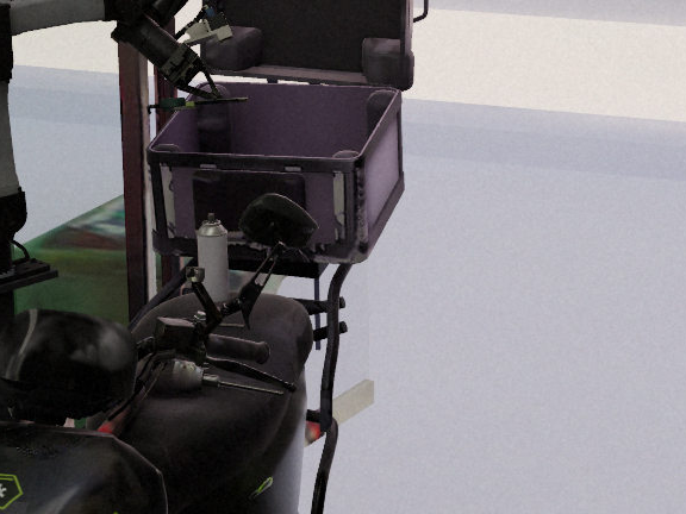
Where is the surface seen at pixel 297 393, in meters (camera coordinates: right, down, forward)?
(-0.077, 0.230, 4.367)

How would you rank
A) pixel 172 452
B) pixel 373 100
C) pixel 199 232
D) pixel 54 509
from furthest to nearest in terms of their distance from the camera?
1. pixel 373 100
2. pixel 199 232
3. pixel 172 452
4. pixel 54 509

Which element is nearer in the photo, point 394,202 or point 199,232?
point 199,232

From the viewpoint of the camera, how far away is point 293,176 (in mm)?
4478

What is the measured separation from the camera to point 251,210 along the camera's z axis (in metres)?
3.71

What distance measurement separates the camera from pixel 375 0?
482.1 centimetres

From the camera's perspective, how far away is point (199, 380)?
4.14m

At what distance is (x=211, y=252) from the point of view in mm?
4423

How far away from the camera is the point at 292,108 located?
4837mm

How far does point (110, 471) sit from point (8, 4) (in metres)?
1.01

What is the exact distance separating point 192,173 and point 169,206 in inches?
3.11

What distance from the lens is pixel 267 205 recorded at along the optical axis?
3.70 m

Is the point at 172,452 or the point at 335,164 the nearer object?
the point at 172,452

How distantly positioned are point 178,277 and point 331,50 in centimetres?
54.9

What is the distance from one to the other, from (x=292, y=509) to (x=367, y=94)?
2.806 ft

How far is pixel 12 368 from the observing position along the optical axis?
354.8 cm

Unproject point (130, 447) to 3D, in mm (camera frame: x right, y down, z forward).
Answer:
(-293, 263, 3572)

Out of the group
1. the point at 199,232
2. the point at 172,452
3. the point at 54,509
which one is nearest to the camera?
the point at 54,509

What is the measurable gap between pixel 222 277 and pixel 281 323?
14.2cm

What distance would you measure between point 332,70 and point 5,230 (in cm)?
85.5

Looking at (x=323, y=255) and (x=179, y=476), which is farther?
(x=323, y=255)

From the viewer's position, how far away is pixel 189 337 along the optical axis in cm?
370.8

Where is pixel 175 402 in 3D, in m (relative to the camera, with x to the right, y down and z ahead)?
(-0.267, 0.233, 4.135)
